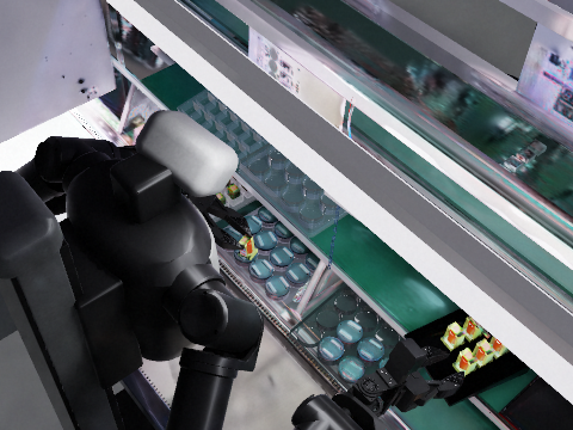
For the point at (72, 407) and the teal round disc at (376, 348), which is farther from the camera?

The teal round disc at (376, 348).

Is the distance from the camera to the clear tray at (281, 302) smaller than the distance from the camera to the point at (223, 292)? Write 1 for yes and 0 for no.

0

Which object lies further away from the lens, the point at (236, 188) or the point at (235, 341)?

The point at (236, 188).

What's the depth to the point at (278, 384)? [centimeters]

Around 180 centimetres.

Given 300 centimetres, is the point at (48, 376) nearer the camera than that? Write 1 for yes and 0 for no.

1

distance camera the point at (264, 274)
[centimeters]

Around 183 centimetres.

